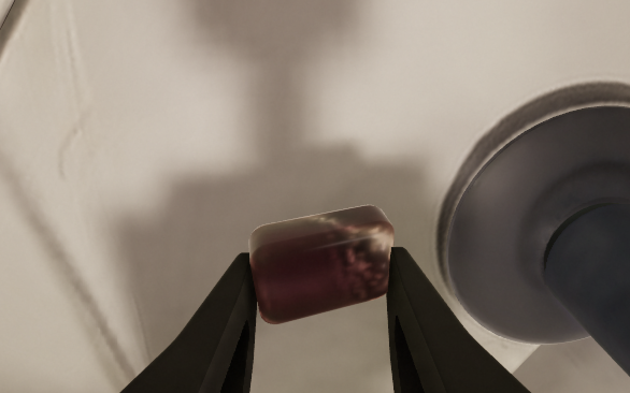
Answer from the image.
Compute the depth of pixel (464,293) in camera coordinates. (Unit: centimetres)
About 20.4 centimeters
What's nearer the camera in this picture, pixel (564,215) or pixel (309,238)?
Pixel (309,238)
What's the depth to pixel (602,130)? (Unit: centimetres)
About 18.1 centimeters
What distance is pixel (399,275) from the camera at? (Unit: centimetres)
About 9.5 centimeters
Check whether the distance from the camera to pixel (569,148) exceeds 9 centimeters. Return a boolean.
True
